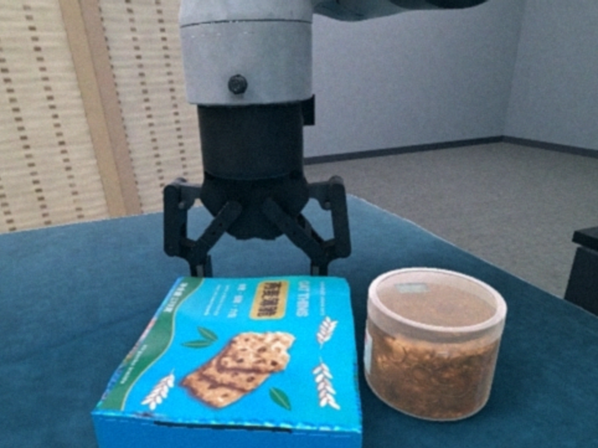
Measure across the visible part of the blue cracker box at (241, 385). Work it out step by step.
Real size ≈ 13.5 cm
Opposite edges: (107, 385), (358, 385)
Size in the image = 358 - 107 = 251 px
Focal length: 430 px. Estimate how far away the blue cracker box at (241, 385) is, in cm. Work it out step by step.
Depth = focal length × real size / size in the image = 430 × 13.5 / 251 = 23.1 cm
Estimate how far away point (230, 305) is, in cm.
31.0
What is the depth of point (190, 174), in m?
1.01
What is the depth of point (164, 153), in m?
0.96
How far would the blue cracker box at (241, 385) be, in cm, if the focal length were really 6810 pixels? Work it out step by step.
Depth = focal length × real size / size in the image = 6810 × 13.5 / 251 = 366.3 cm
